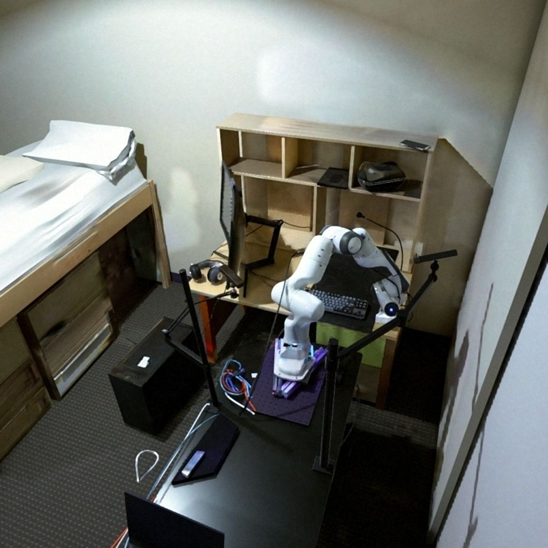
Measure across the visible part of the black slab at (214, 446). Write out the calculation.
Physical span ≈ 29.0 cm
Edge pixels: (190, 481), (232, 421)
Span in pixels = √((232 - 190)² + (481 - 421)²) = 73 px
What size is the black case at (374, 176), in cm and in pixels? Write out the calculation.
Physical span ≈ 26.3 cm
Edge pixels: (356, 177), (406, 176)
Span in pixels = √((406 - 356)² + (177 - 176)²) = 50 px
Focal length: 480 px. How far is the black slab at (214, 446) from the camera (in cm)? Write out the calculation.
Distance from the camera = focal length × physical span / span in pixels = 480 × 29.0 / 73 = 190.7 cm
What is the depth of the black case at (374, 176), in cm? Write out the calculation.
Distance from the camera = focal length × physical span / span in pixels = 480 × 26.3 / 50 = 252.5 cm
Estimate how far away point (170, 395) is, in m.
2.86
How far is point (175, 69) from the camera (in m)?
2.99
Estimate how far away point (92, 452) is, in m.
2.76
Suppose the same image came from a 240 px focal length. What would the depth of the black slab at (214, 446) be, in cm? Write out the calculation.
Distance from the camera = focal length × physical span / span in pixels = 240 × 29.0 / 73 = 95.3 cm
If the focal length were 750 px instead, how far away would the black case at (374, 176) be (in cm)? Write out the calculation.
Distance from the camera = focal length × physical span / span in pixels = 750 × 26.3 / 50 = 394.5 cm
